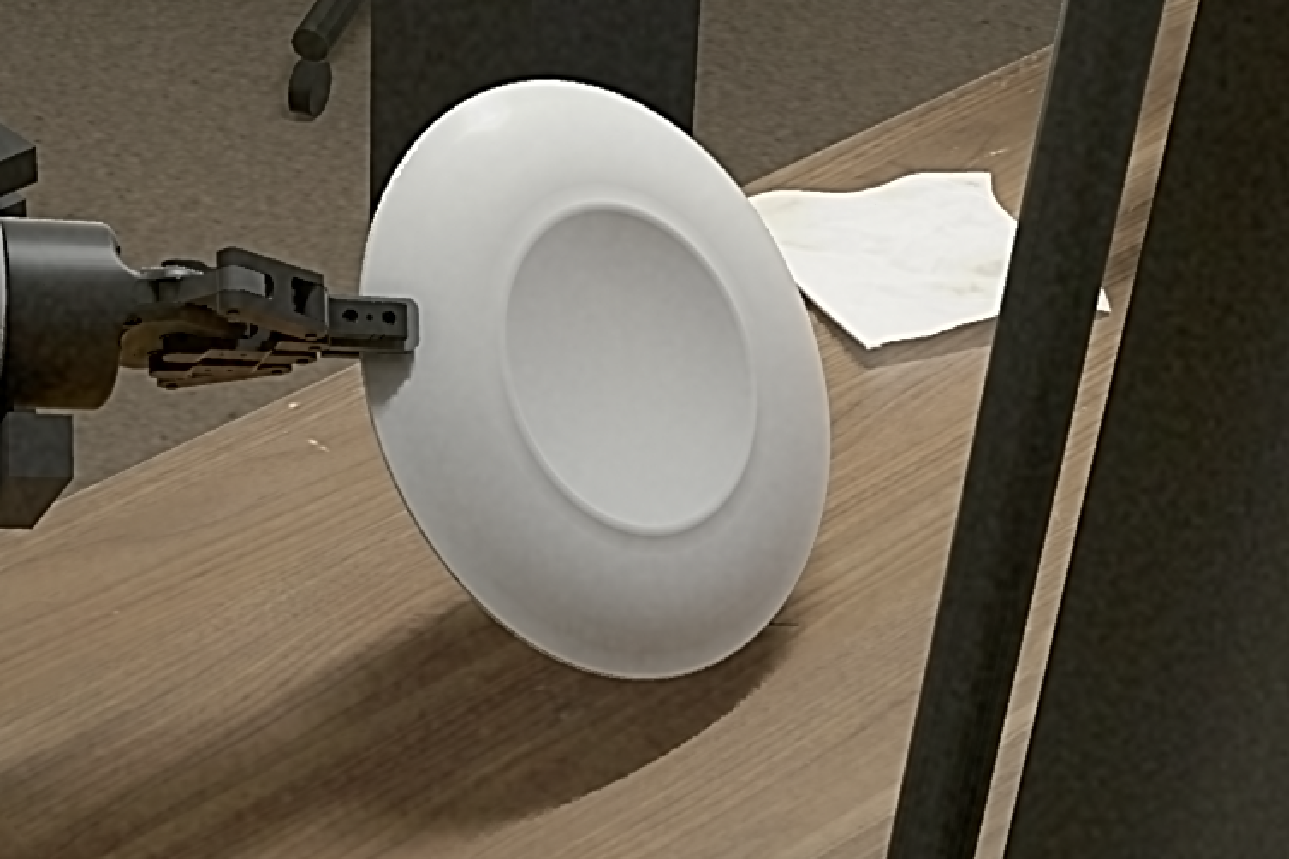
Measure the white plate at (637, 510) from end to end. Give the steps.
True span ~ 26.0 cm
Edge pixels: (457, 108), (730, 655)
Span in the image = sqrt((730 - 457)**2 + (655 - 108)**2) = 611 px
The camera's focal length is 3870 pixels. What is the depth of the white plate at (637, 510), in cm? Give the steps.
Depth = focal length * true span / span in the image = 3870 * 26.0 / 611 = 164.7 cm
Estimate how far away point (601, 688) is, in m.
1.673
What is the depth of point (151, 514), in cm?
177.6
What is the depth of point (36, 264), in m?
1.500
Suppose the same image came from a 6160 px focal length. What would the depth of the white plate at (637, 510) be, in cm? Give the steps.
Depth = focal length * true span / span in the image = 6160 * 26.0 / 611 = 262.1 cm
